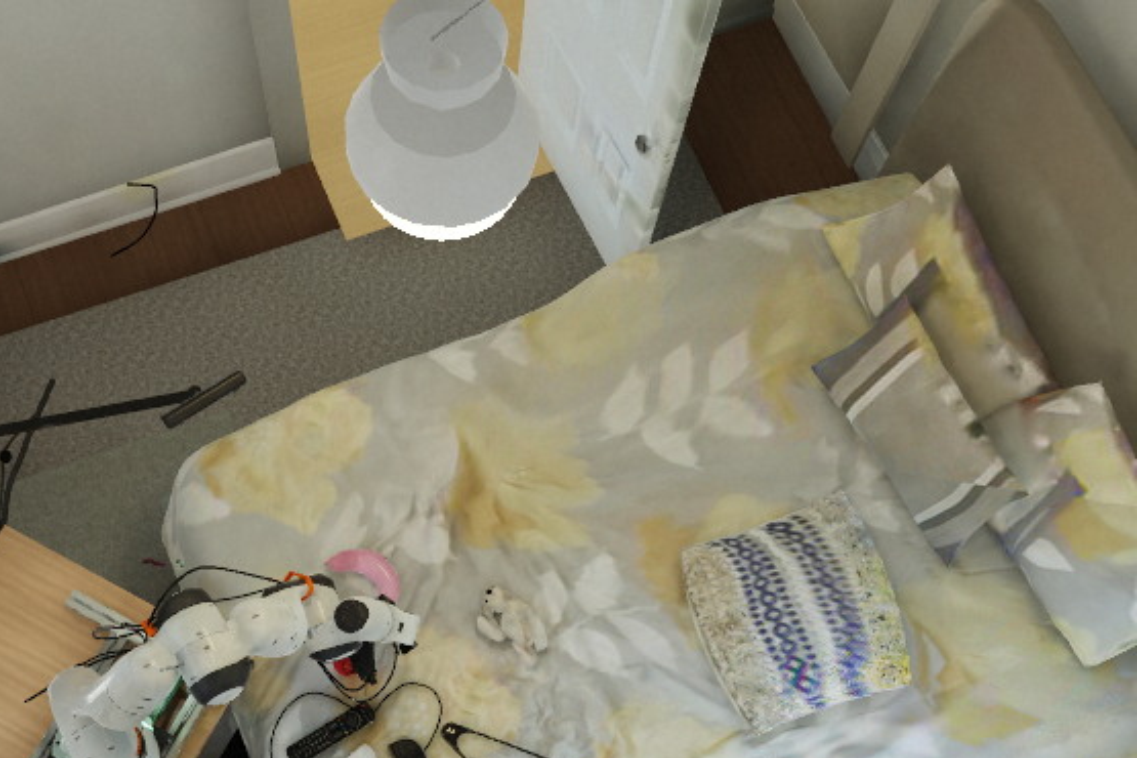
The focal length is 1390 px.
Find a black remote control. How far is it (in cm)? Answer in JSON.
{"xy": [341, 730], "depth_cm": 313.0}
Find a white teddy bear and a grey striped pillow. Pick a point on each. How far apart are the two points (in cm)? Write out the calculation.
White teddy bear: pixel (515, 629), depth ≈ 319.9 cm
Grey striped pillow: pixel (892, 357), depth ≈ 330.6 cm
Offset across the image ≈ 109.8 cm
Depth offset = 330.6 - 319.9 = 10.7 cm
Distance = sqrt(offset across the image^2 + depth offset^2) = sqrt(109.8^2 + 10.7^2) = 110.3 cm
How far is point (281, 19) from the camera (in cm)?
371.2
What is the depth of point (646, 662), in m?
3.237
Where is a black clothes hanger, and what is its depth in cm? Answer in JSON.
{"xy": [447, 732], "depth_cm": 316.0}
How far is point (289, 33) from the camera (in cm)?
377.7
